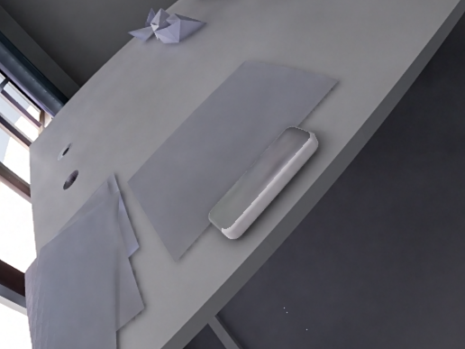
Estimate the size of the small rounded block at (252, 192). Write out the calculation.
Real size ~ 13.3 cm
Opposite edges: (219, 229), (308, 131)
Apparent size = sqrt((308 - 219)**2 + (229 - 131)**2) = 132 px
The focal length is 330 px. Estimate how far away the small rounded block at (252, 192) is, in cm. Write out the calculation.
Depth = focal length * real size / apparent size = 330 * 13.3 / 132 = 33.2 cm
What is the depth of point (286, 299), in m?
1.04
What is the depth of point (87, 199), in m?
0.55
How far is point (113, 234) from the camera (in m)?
0.43
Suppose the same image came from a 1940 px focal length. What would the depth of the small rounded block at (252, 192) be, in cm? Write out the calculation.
Depth = focal length * real size / apparent size = 1940 * 13.3 / 132 = 195.5 cm
